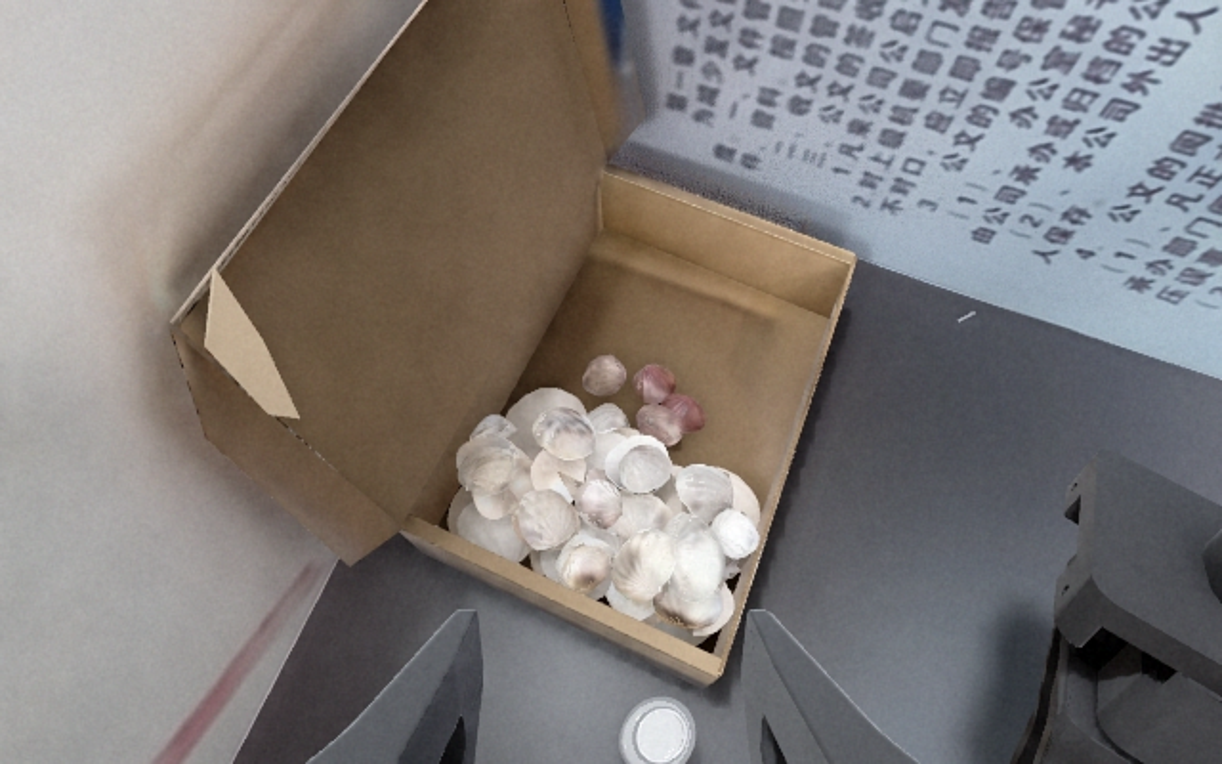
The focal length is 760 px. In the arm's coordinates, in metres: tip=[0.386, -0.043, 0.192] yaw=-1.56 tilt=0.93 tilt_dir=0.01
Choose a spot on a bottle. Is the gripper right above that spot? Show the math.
Bottle: pixel (655, 724)
Spot straight below the gripper: (611, 703)
Offset right in the image ~ 0.013 m
Offset up in the image ~ -0.008 m
Image right, in the arm's axes = (cos(yaw), sin(yaw)) = (cos(-1.56), sin(-1.56)) = (0.011, -1.000)
Image up, in the arm's axes = (-sin(yaw), cos(yaw)) = (1.000, 0.011)
Move = offset right * image right + offset up * image up = 0.013 * (0.011, -1.000) + (-0.008) * (1.000, 0.011) = (-0.008, -0.013) m
Goal = tip + move = (0.386, -0.043) + (-0.008, -0.013) = (0.378, -0.056) m
Length of the move = sqrt((-0.008)**2 + (-0.013)**2) = 0.015 m
Lined up (within 0.02 m)? 0.015 < 0.02, so yes
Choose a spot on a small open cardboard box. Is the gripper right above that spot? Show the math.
Small open cardboard box: pixel (449, 287)
Spot straight below the gripper: (611, 703)
Offset right in the image ~ -0.053 m
Offset up in the image ~ 0.122 m
Image right, in the arm's axes = (cos(yaw), sin(yaw)) = (cos(-1.56), sin(-1.56)) = (0.011, -1.000)
Image up, in the arm's axes = (-sin(yaw), cos(yaw)) = (1.000, 0.011)
Move = offset right * image right + offset up * image up = -0.053 * (0.011, -1.000) + 0.122 * (1.000, 0.011) = (0.121, 0.054) m
Goal = tip + move = (0.386, -0.043) + (0.121, 0.054) = (0.507, 0.011) m
Length of the move = sqrt(0.121**2 + 0.054**2) = 0.133 m
Lined up (within 0.02 m)? 0.133 >= 0.02, so no
